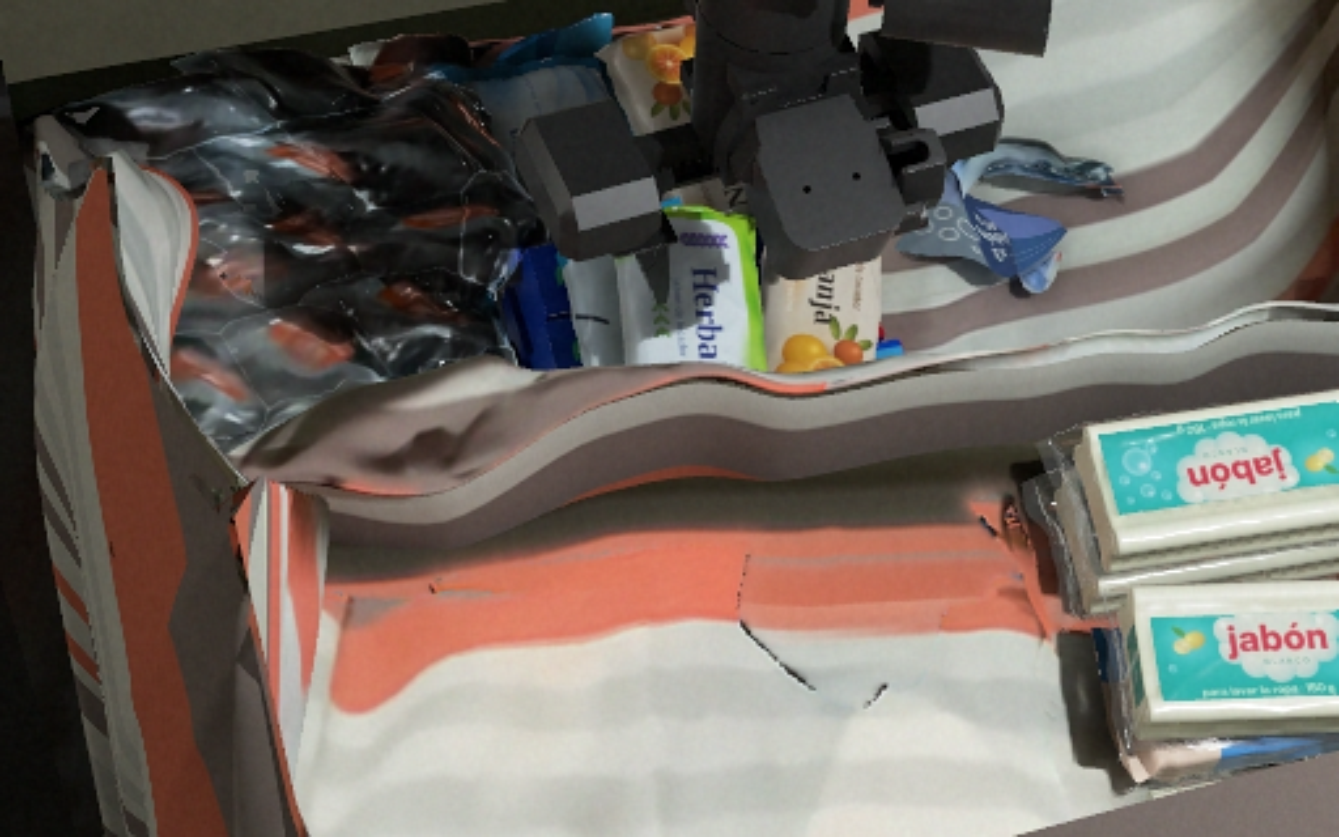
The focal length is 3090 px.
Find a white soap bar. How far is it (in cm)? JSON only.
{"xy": [1225, 663], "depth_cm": 118.6}
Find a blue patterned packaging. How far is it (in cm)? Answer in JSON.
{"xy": [979, 236], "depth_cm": 143.9}
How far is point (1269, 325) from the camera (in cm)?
125.7
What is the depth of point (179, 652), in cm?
89.7
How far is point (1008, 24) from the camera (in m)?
1.112
